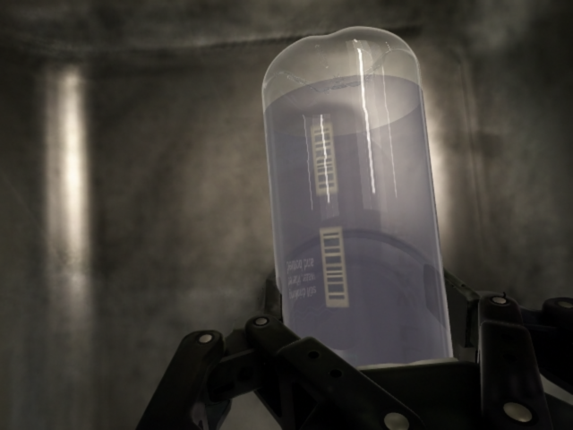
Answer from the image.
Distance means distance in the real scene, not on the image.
The spot at pixel (75, 109) lies at a distance from the spot at pixel (59, 72) of about 22 mm.
The estimated depth of the spot at pixel (277, 312) from the camera is 126 mm.
The 3D distance between the spot at pixel (88, 296) and the spot at pixel (277, 312) comes to 119 mm.
The direct distance between the spot at pixel (469, 172) and the spot at pixel (528, 50) works out to 71 mm.
The z-distance from the camera to the spot at pixel (484, 138) is 195 mm.
The distance between the lens and the spot at pixel (88, 296) is 183 mm.
